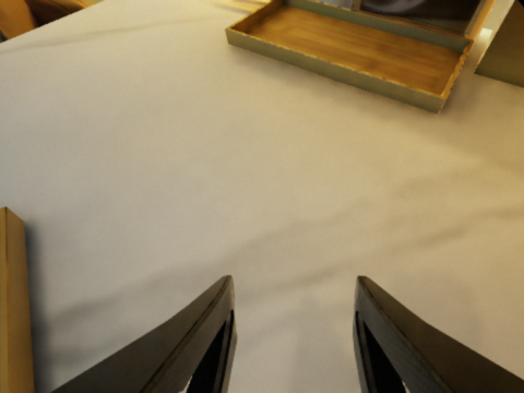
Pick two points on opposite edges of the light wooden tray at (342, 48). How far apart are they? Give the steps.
Physical size ≈ 28.1 cm
Opposite edges: (254, 10), (456, 77)
Size in pixels = √((456 - 254)² + (77 - 10)²) = 213 px
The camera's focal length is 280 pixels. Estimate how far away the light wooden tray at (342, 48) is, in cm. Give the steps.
Distance from the camera = focal length · physical size / size in pixels = 280 · 28.1 / 213 = 36.9 cm
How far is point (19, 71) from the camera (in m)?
0.340
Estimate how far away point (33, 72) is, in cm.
33.9
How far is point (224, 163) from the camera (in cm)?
25.6
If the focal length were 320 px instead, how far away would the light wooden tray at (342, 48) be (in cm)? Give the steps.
Distance from the camera = focal length · physical size / size in pixels = 320 · 28.1 / 213 = 42.2 cm
